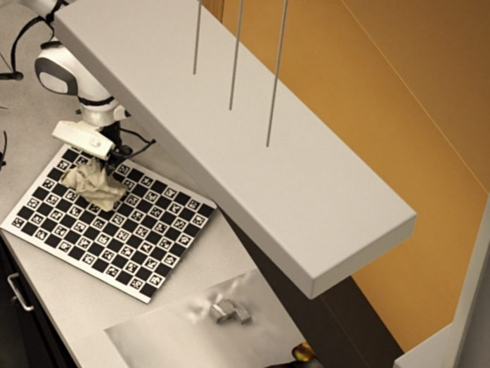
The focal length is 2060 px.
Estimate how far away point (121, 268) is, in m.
4.407
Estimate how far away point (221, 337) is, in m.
4.331
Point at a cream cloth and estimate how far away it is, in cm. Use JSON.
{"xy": [76, 179], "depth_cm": 440.4}
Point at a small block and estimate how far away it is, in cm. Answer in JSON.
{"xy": [226, 309], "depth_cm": 434.4}
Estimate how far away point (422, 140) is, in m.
3.118
